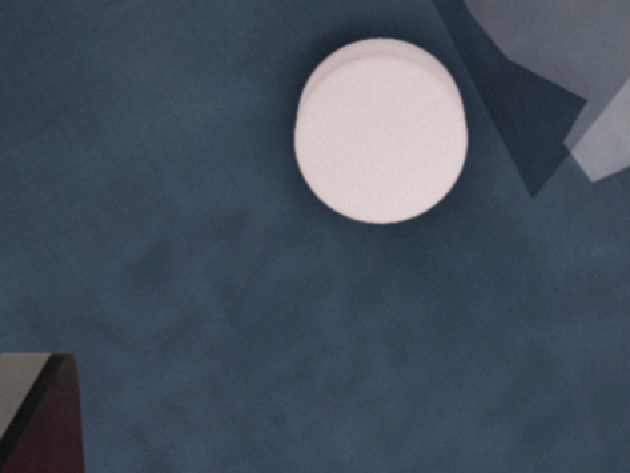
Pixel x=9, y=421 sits thirteen centimetres from the camera.
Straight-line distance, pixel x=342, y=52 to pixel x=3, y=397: fifteen centimetres.
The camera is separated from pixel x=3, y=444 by thirteen centimetres.
